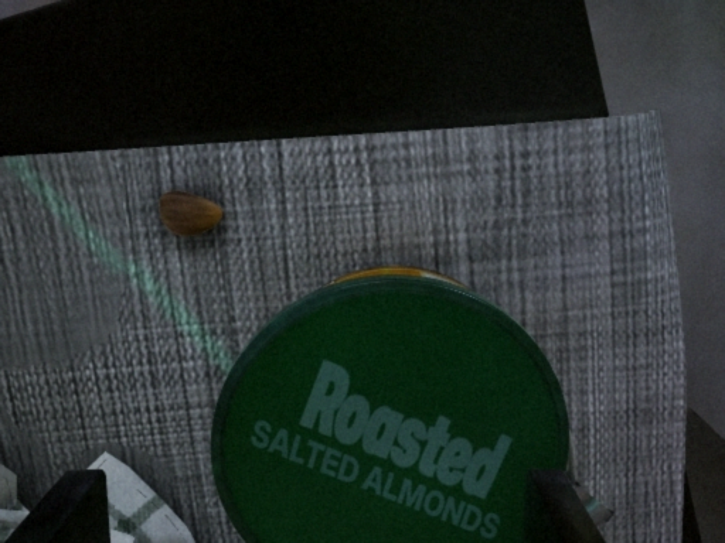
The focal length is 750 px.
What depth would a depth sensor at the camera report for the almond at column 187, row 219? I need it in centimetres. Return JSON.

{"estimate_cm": 22.9}

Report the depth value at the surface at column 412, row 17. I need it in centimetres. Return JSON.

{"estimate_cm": 22.5}

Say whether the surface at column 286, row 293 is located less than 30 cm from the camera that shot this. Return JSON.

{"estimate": true}

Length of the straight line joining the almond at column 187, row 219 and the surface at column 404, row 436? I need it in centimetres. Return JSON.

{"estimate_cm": 9.6}

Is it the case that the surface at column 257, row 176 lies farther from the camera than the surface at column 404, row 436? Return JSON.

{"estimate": true}

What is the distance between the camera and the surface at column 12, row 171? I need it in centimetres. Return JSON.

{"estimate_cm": 23.1}

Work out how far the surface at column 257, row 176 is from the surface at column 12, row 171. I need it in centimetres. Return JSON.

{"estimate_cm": 7.5}

